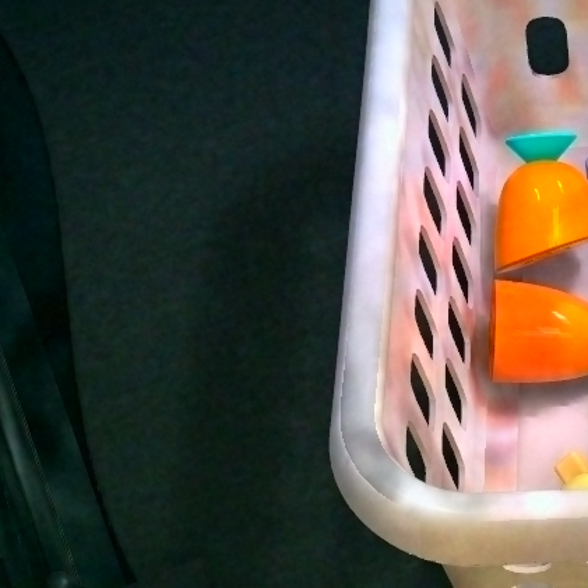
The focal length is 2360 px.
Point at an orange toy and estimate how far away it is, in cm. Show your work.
Location: (585, 338)
Edge pixels: (554, 289), (554, 381)
Span in pixels = 381 - 289 = 92 px
Real span: about 3.0 cm
Depth = focal length * real span / span in pixels = 2360 * 3.0 / 92 = 77.0 cm
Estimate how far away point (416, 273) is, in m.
0.718
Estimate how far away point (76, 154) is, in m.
0.885
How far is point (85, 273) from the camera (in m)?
0.846
